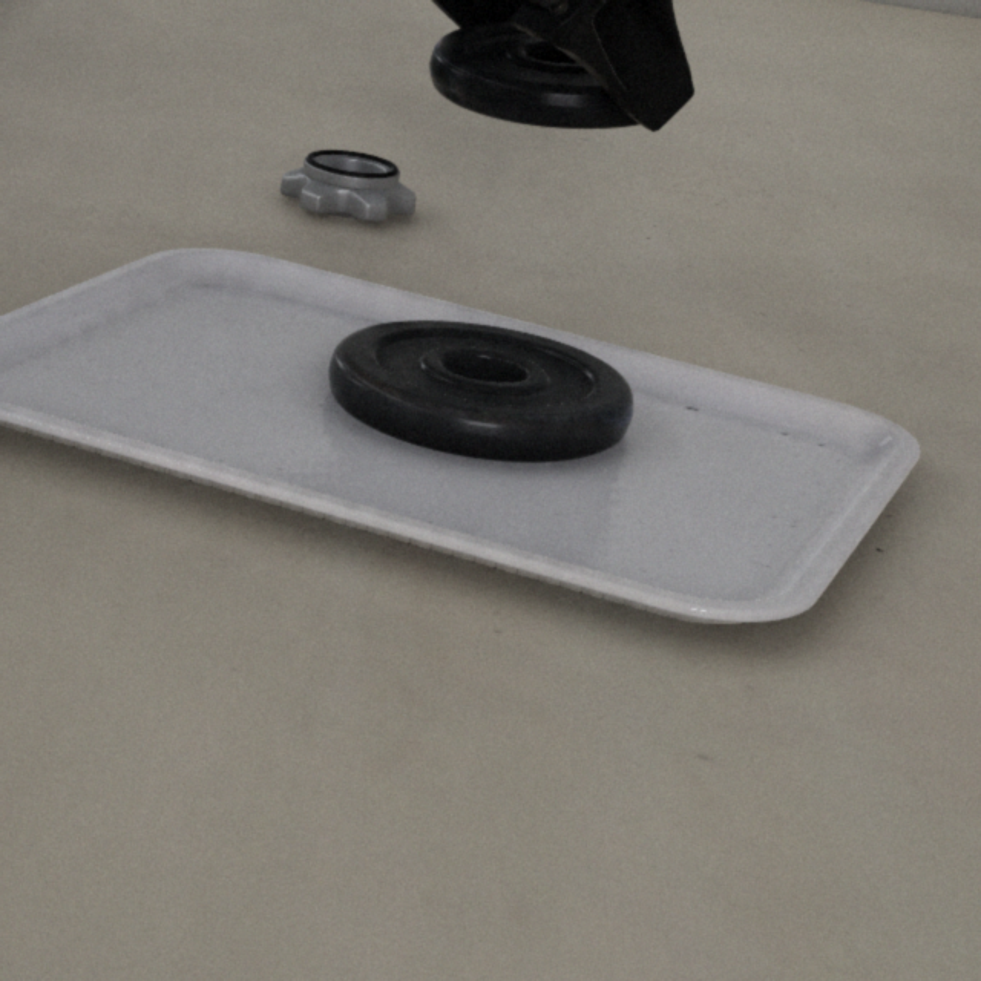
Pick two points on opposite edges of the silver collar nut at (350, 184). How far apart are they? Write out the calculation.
True size ≈ 5.2 cm
Edge pixels: (285, 173), (415, 195)
Size in the image = √((415 − 285)² + (195 − 173)²) = 132 px
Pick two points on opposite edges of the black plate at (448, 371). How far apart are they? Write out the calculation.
True size ≈ 9.2 cm
Edge pixels: (328, 366), (632, 417)
Size in the image = √((632 − 328)² + (417 − 366)²) = 308 px
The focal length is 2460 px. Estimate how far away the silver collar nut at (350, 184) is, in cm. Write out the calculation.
Depth = focal length × true size ÷ size in the image = 2460 × 5.2 ÷ 132 = 96.9 cm
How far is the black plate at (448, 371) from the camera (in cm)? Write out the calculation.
Depth = focal length × true size ÷ size in the image = 2460 × 9.2 ÷ 308 = 73.5 cm
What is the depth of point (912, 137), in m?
1.286
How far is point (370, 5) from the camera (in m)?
1.407
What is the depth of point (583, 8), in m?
0.781
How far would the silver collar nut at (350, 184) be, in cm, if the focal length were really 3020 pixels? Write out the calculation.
Depth = focal length × true size ÷ size in the image = 3020 × 5.2 ÷ 132 = 119.0 cm
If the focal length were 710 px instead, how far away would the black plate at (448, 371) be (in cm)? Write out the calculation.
Depth = focal length × true size ÷ size in the image = 710 × 9.2 ÷ 308 = 21.2 cm
